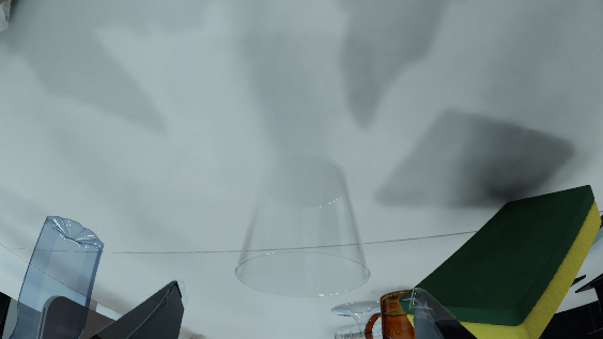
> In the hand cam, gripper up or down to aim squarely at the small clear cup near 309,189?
Up.
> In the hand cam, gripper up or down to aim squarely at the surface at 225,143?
Up.
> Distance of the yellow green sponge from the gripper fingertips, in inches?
4.0 inches.
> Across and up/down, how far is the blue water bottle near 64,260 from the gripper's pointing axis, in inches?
7.2 inches left, then 1.7 inches down.
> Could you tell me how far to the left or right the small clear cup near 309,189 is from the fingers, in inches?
0.3 inches right.
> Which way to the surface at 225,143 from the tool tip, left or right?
Left.
